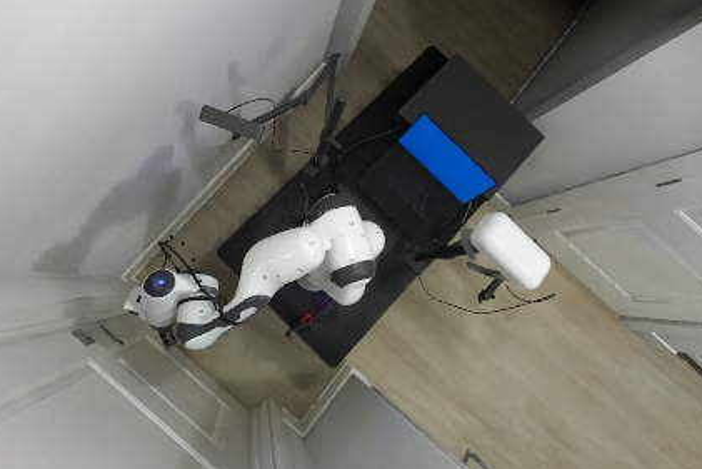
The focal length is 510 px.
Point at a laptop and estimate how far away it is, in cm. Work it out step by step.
Position in the image: (411, 197)
Endpoints: (390, 219), (461, 147)
Span in pixels = √((461 - 390)² + (219 - 147)²) = 101 px
Actual span ≈ 37.5 cm
Depth = focal length × actual span / span in pixels = 510 × 37.5 / 101 = 189.4 cm
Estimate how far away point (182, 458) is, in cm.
137.5
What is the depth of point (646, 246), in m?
2.16
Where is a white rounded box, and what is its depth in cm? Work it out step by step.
Position in the image: (494, 237)
Endpoints: (469, 225), (537, 286)
Span in pixels = √((537 - 469)² + (286 - 225)²) = 91 px
Actual span ≈ 20.7 cm
Depth = focal length × actual span / span in pixels = 510 × 20.7 / 91 = 116.0 cm
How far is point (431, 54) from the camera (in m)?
2.08
